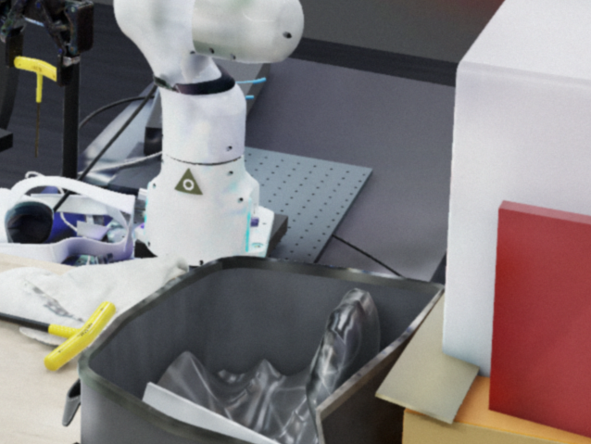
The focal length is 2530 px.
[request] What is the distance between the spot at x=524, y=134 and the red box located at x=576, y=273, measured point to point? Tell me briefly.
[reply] About 0.13 metres apart.
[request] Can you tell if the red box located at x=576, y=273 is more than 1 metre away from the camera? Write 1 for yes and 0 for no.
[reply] 1
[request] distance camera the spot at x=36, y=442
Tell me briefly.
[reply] 2.79 metres from the camera.
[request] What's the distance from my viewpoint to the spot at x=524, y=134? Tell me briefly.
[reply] Approximately 2.19 metres.
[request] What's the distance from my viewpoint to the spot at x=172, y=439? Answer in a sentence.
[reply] I'd say 2.23 metres.
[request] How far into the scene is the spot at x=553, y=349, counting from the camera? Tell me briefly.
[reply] 2.19 metres from the camera.
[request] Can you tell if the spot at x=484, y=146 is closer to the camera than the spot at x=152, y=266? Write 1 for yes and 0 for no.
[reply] 1
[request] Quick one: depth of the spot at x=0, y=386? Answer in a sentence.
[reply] The camera is 2.90 metres from the spot at x=0, y=386.
